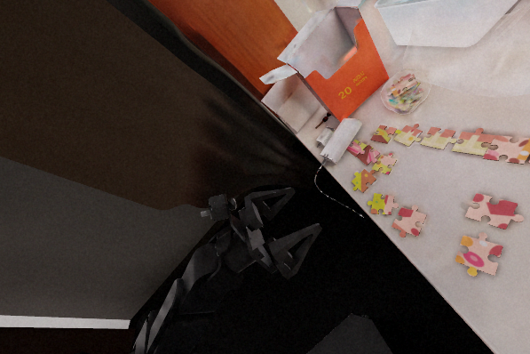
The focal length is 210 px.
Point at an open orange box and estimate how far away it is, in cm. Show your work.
Pixel: (320, 50)
Opposite edges: (319, 10), (388, 79)
Size in the image = sqrt((388 - 319)^2 + (79 - 10)^2) = 98 px
Actual size: about 29.8 cm
Depth = focal length * actual size / size in the image = 210 * 29.8 / 98 = 63.9 cm
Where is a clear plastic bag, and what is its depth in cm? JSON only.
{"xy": [519, 54], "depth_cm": 36.2}
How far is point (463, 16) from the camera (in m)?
0.44
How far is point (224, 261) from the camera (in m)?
0.30
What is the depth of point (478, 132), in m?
0.39
